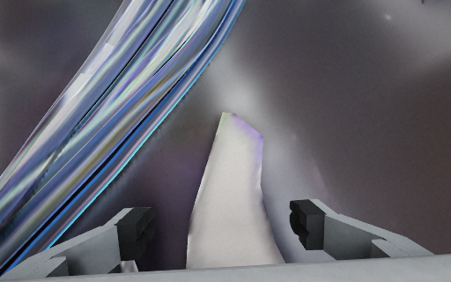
Input: How far should the end effector advance along its axis to be level with point (95, 99) in millimeters?
Output: Around 63 mm
Input: In this image, how far are the gripper's fingertips from the white paper scrap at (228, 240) in millimeters?
Output: Around 39 mm
Input: What about point (145, 92), within 60 mm of the jaw tips? Answer yes or no.
Output: No
Input: remaining fingertip advance to point (156, 0) in millimeters?
Output: Around 116 mm
Input: How should the TCP move vertically in its camera image, up or down, to point straight at point (95, 99)?
Output: Up
Input: To get my fingers lined up with point (95, 99), which way and how far do I move sideways in millimeters?
Output: 119 mm left
Input: Across and up/down, how far is point (156, 0) from where the TCP is pointing in millimeters?
Output: 79 mm left; 202 mm up
